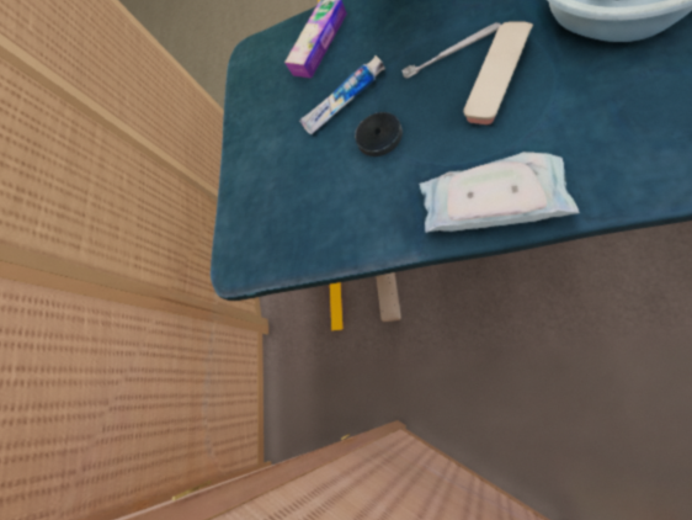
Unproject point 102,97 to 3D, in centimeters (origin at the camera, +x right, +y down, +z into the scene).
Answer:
(-72.0, -48.2, 98.6)

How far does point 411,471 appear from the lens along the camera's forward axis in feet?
2.620

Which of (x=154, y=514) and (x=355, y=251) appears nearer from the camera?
(x=154, y=514)

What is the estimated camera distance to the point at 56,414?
2.216ft

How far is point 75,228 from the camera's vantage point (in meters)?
0.788

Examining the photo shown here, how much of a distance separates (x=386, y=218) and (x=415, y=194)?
0.064 metres

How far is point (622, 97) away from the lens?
0.529m

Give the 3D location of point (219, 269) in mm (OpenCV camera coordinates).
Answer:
(-252, 15, 693)

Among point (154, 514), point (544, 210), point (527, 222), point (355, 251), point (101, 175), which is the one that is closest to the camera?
point (154, 514)

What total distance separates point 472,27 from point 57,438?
1111 mm

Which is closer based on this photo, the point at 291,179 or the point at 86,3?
the point at 291,179

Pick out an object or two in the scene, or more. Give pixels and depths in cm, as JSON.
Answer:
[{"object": "round disc", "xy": [387, 133], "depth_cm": 63.1}]

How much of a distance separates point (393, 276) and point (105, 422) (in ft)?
3.083

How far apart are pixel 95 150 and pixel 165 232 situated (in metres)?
0.287

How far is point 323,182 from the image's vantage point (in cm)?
67.0

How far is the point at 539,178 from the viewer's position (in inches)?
19.40

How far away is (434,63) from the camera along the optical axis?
66.5 centimetres

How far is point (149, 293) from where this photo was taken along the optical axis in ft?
3.058
